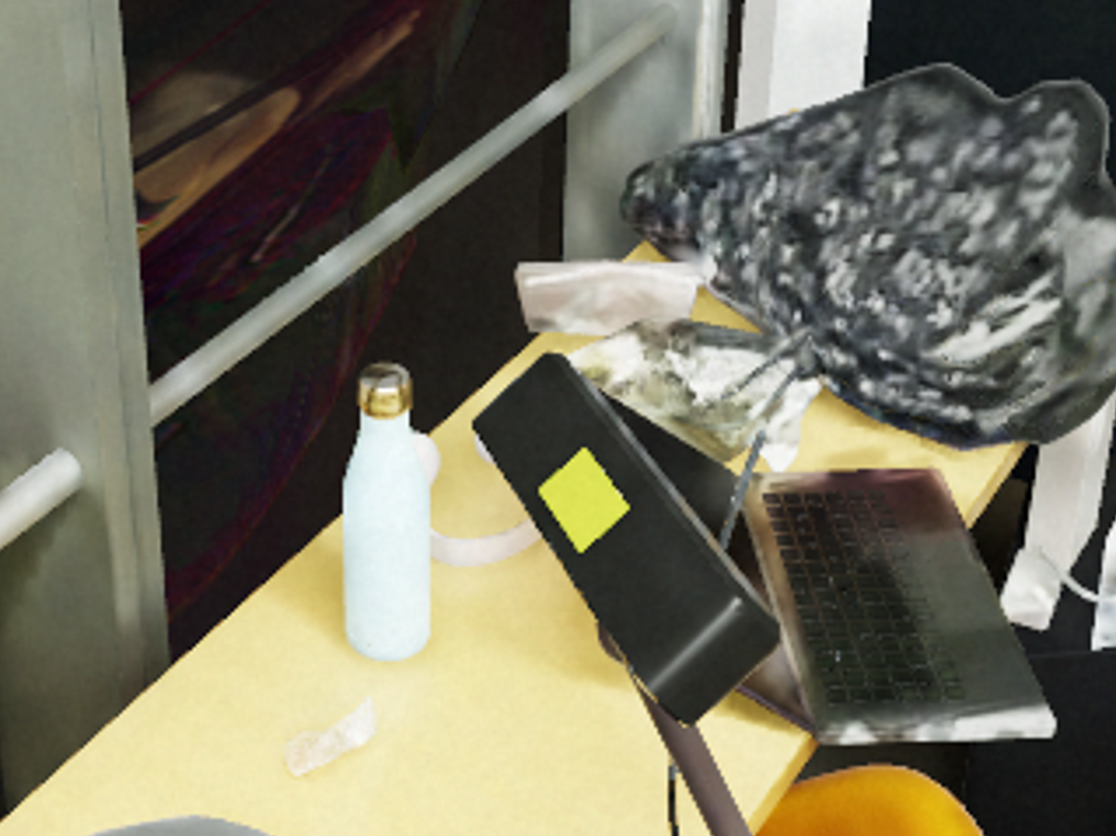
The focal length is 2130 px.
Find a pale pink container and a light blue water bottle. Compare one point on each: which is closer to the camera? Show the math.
Pale pink container: pixel (582, 306), depth ≈ 212.3 cm
Light blue water bottle: pixel (372, 617), depth ≈ 170.4 cm
Compare the depths: 170.4 < 212.3
Answer: light blue water bottle
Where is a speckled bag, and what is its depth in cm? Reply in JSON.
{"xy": [904, 274], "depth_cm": 196.9}
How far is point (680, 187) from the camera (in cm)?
223.2
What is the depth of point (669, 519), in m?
0.683
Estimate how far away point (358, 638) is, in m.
1.724
